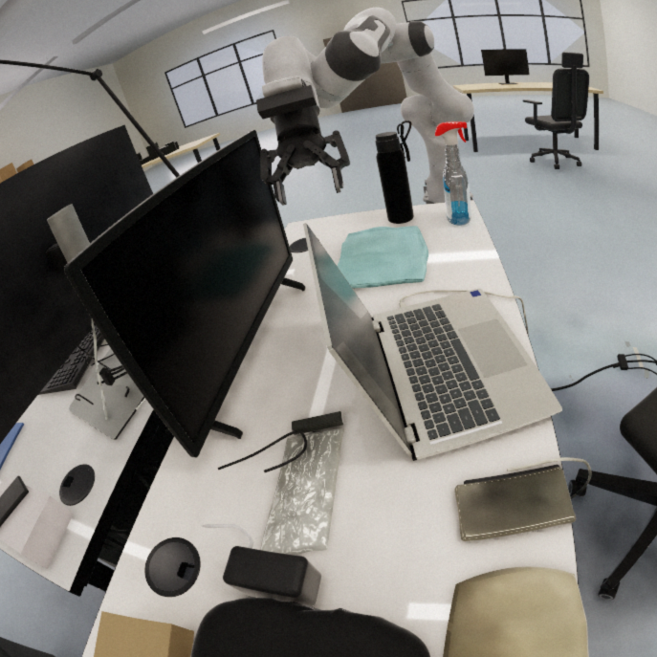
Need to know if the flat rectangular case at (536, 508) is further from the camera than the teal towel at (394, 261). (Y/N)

N

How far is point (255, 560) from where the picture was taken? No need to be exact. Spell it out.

Thirty-four centimetres

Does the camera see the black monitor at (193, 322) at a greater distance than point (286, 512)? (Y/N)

Y

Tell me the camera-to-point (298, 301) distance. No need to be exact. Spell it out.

Eighty-four centimetres

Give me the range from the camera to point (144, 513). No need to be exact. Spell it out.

Forty-nine centimetres

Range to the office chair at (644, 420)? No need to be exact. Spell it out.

Sixty-seven centimetres

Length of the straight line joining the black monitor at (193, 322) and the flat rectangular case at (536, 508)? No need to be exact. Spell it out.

Fifty-two centimetres

